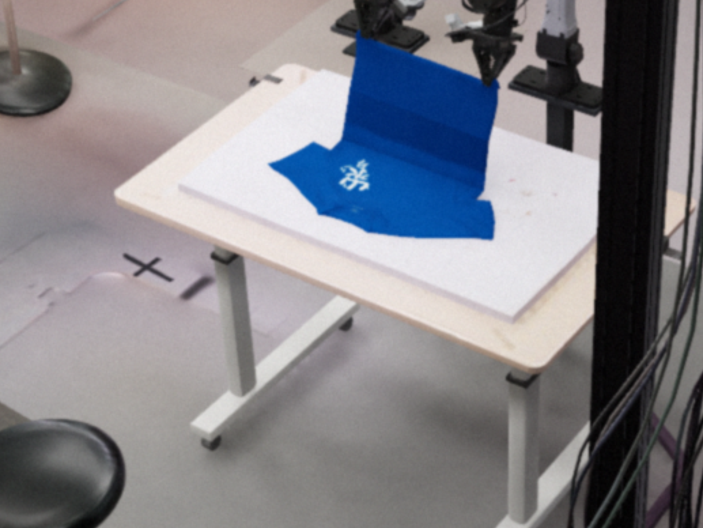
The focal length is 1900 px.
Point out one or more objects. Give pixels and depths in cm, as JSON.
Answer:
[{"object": "white mat", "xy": [492, 278], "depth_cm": 348.9}]

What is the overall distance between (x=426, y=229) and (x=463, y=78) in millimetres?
301

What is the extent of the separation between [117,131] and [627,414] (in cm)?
281.8

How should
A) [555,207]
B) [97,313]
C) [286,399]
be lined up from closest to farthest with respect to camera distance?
[555,207] < [286,399] < [97,313]

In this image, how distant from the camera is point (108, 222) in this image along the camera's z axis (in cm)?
484.4

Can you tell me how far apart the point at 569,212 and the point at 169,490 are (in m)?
1.076

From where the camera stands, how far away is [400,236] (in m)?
3.602

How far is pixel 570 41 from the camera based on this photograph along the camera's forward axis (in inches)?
151.22

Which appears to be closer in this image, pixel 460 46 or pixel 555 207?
pixel 555 207

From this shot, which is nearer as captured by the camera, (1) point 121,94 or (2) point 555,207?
(2) point 555,207

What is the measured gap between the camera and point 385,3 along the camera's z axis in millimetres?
3705

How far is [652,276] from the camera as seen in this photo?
8.162 feet

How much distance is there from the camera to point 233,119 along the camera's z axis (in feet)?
13.106

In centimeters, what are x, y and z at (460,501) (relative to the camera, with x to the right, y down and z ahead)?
(22.8, 49.7, 398.8)

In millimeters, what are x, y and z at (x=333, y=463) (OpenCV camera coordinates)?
(-38, 430, 4097)

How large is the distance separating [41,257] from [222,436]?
83.9cm

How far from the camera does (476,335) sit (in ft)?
11.127

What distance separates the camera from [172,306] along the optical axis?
455.6 centimetres
